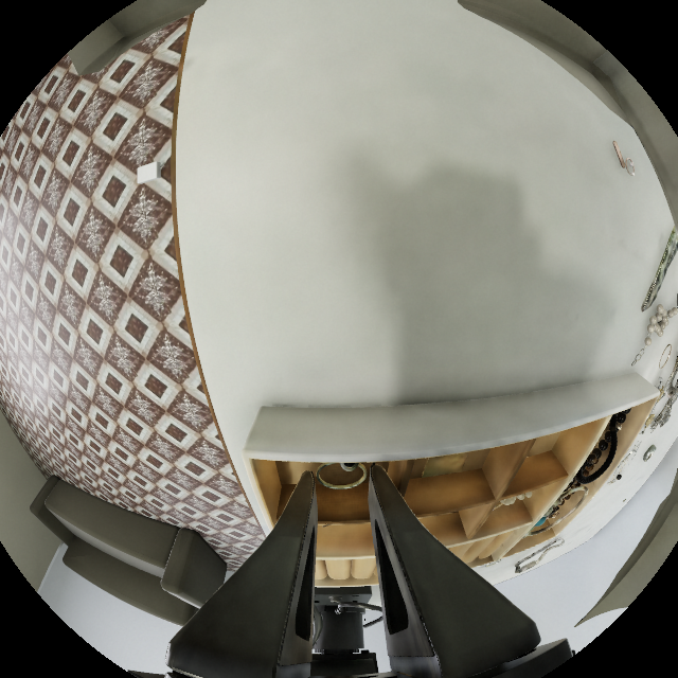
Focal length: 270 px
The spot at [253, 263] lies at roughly 7 cm from the camera.
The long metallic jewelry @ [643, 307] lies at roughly 7 cm from the camera.
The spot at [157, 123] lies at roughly 56 cm from the camera.
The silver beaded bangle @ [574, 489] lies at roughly 11 cm from the camera.
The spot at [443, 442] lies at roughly 7 cm from the camera.
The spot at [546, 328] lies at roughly 8 cm from the camera.
